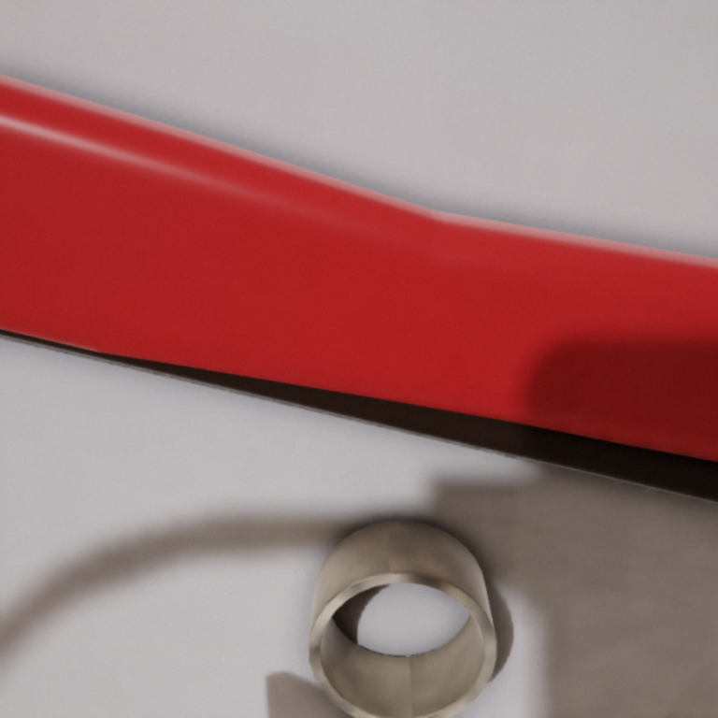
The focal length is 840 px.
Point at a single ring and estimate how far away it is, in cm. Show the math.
Position in the image: (430, 685)
Opposite edges: (311, 619), (492, 619)
Span in pixels = 492 − 311 = 181 px
Real span ≈ 2.4 cm
Distance = focal length × real span / span in pixels = 840 × 2.4 / 181 = 11.1 cm
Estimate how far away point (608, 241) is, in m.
0.10
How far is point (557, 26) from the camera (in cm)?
10.0
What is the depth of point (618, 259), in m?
0.10
